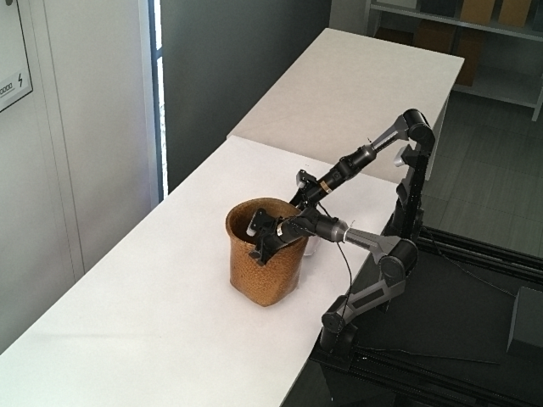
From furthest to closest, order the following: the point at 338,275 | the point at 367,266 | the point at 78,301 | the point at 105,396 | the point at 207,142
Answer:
the point at 207,142 → the point at 367,266 → the point at 338,275 → the point at 78,301 → the point at 105,396

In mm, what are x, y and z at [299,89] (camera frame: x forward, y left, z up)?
(3161, -130, 523)

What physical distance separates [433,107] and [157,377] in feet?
6.073

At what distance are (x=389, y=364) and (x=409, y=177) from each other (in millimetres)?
623

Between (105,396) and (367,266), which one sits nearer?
(105,396)

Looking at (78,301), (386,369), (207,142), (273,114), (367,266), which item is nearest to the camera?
(386,369)

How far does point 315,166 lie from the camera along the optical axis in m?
2.659

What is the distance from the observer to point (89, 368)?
185.8 cm

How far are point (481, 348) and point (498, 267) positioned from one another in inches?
13.89

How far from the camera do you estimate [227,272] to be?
2.175 meters

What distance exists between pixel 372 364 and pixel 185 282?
2.033 ft

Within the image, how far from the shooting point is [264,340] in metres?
1.966

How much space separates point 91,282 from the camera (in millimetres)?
2110

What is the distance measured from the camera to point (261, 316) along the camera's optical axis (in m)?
2.036

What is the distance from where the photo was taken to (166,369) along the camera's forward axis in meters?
1.869

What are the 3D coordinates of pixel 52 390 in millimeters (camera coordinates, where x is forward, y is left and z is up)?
(1797, 571, -487)

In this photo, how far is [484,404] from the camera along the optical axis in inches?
73.00

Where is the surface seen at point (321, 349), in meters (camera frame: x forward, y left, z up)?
(1.902, -0.139, -0.404)

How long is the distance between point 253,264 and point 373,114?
1291 mm

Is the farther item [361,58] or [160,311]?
[361,58]

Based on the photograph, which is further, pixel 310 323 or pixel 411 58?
pixel 411 58

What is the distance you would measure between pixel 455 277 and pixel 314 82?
1334 mm

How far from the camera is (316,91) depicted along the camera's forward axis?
3.156 m
